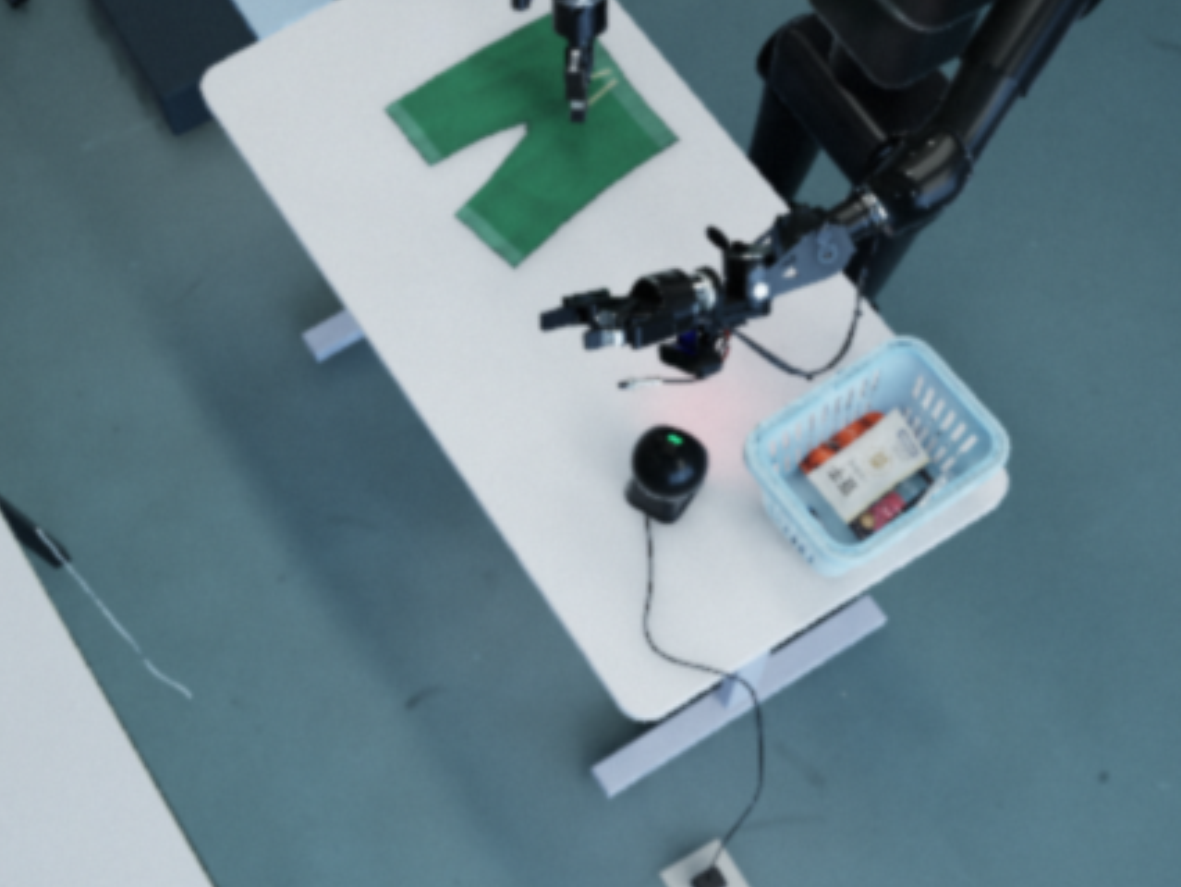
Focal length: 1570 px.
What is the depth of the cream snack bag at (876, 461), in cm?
211.2
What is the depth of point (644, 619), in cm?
199.8
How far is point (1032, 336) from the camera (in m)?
2.95
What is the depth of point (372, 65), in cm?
234.2
